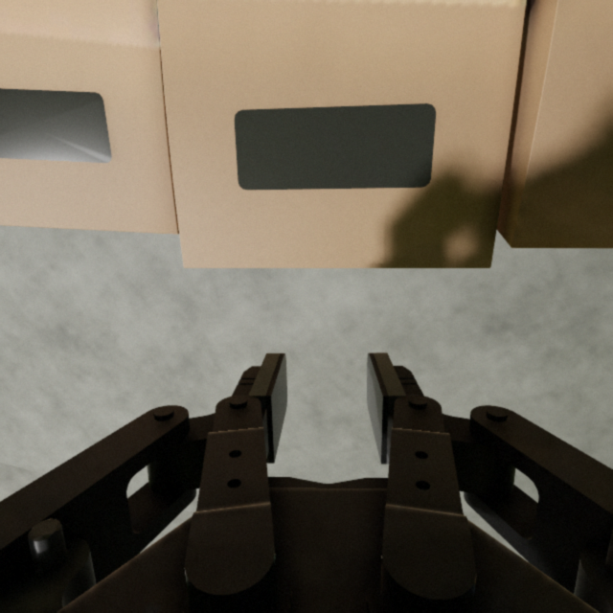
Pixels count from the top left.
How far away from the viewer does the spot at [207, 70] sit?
Approx. 16.8 centimeters.
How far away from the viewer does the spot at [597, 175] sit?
Approx. 15.4 centimeters.
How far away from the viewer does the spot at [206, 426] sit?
Approx. 11.3 centimeters.
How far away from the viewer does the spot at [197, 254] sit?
Approx. 19.4 centimeters.
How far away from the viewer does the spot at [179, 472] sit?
Approx. 10.8 centimeters.
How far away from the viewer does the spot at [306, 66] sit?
Approx. 16.4 centimeters.
